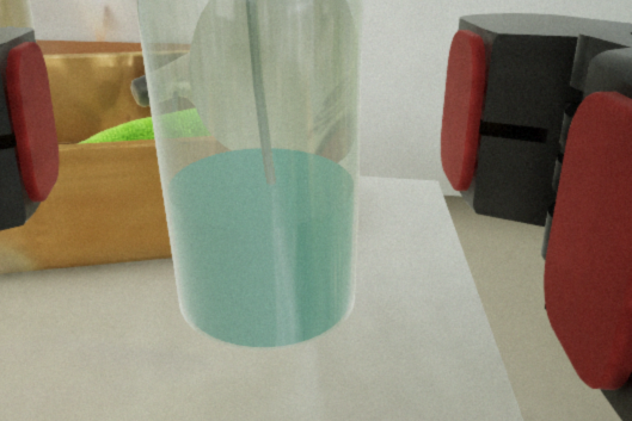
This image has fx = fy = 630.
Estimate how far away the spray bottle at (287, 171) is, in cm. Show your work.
Physical span: about 5.7 cm
Endpoints: (160, 171), (359, 171)
Span in pixels = 359 - 160 = 199 px
Depth = focal length * physical span / span in pixels = 630 * 5.7 / 199 = 18.0 cm
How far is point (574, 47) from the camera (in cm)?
11.6
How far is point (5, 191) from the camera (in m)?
0.13
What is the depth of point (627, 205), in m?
0.07
